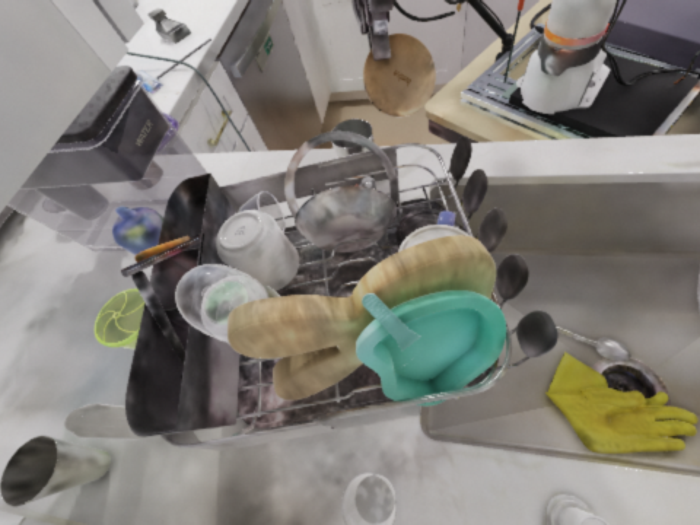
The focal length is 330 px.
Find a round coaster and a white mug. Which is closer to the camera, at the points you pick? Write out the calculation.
Round coaster: pixel (397, 94), depth ≈ 43.4 cm
White mug: pixel (255, 257), depth ≈ 37.9 cm
Compare the depths: 37.9 < 43.4
Answer: white mug
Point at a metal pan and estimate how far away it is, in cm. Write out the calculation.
Location: (346, 216)
Edges: (296, 228), (395, 205)
Span in pixels = √((395 − 296)² + (228 − 205)²) = 102 px
Real span ≈ 12.9 cm
Distance = focal length × real span / span in pixels = 330 × 12.9 / 102 = 41.7 cm
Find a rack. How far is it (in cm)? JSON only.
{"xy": [155, 404], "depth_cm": 32.4}
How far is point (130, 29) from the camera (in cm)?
17.0
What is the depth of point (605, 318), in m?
0.640
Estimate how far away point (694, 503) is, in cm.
32.2
